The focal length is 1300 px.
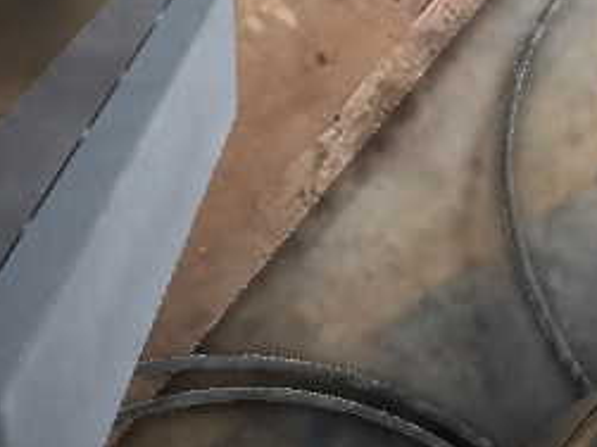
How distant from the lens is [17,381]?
0.051 m

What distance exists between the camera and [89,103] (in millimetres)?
73

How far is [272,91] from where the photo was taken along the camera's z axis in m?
0.731

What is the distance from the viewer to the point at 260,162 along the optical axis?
715 mm

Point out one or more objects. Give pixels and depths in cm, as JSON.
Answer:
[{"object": "thin dark curved strand", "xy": [510, 124], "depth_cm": 77.2}]

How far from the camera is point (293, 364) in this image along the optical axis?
0.679m

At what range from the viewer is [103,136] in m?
0.070

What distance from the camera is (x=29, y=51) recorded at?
46.3 cm

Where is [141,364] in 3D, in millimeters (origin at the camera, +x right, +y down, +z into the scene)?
(-78, 71, 656)

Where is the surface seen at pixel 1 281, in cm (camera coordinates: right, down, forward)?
(-1.3, 0.2, 5.6)

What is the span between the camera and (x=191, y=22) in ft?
0.282
